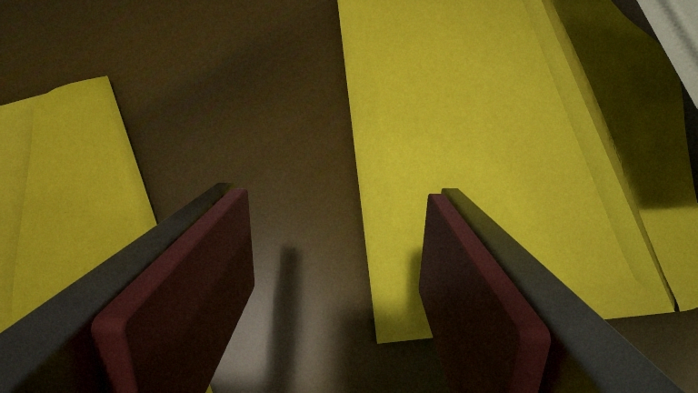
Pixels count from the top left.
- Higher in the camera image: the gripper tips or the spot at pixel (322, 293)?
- The gripper tips
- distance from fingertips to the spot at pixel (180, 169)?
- 8.4 cm
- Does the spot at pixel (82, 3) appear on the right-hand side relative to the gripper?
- No
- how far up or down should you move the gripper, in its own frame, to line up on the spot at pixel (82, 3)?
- Up 6.4 cm
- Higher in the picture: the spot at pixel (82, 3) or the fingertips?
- The spot at pixel (82, 3)
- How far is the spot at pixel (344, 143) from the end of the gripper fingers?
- 7.4 cm
